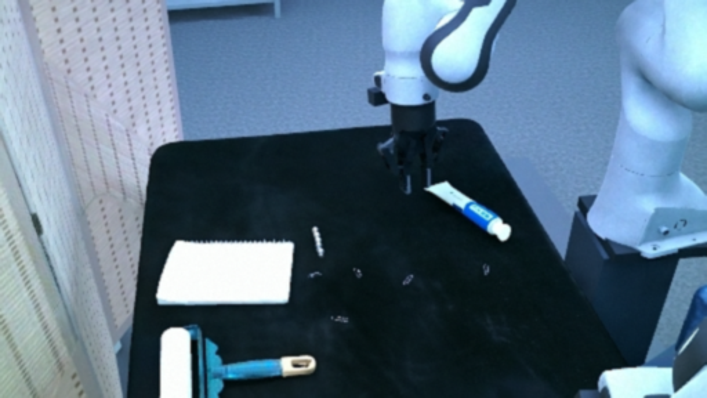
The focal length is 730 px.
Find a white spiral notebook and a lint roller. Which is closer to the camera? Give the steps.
White spiral notebook: pixel (249, 277), depth ≈ 121.8 cm
Lint roller: pixel (176, 344), depth ≈ 105.0 cm
Depths: 105.0 < 121.8
Answer: lint roller
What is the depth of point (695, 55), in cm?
101.8
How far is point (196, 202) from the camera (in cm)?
140.1
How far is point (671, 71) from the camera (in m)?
1.05
